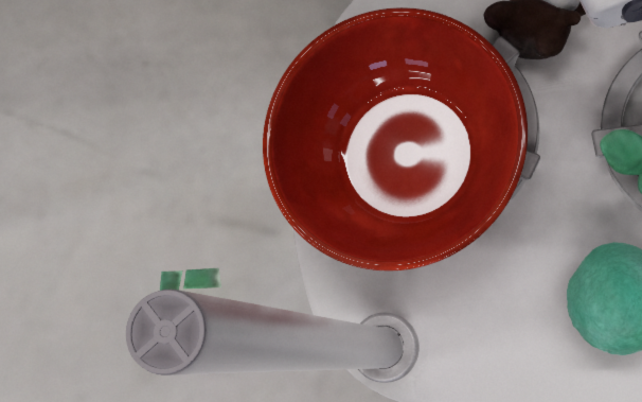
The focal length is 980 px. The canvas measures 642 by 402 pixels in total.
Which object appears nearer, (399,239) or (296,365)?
(296,365)

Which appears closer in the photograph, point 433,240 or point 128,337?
point 128,337

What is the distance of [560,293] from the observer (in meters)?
0.611

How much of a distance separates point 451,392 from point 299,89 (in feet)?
0.698

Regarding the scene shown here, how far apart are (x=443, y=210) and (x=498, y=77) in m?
0.092

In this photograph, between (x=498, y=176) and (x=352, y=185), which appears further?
(x=352, y=185)

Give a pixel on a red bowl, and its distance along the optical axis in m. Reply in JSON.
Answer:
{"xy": [410, 123], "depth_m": 0.628}

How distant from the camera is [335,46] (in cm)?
60.6

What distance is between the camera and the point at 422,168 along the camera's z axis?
621 millimetres

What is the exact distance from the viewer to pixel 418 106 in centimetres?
62.9

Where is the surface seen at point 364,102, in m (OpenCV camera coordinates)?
(0.029, -0.064, 0.637)

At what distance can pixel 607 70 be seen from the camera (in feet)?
2.057

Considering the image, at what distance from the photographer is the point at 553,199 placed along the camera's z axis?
622 millimetres

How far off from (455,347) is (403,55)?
0.617ft

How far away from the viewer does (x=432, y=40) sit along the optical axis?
60.1 centimetres

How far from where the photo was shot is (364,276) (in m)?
0.648

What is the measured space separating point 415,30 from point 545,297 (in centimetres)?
18.6

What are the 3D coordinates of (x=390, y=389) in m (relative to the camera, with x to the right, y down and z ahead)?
(0.044, 0.120, 0.630)
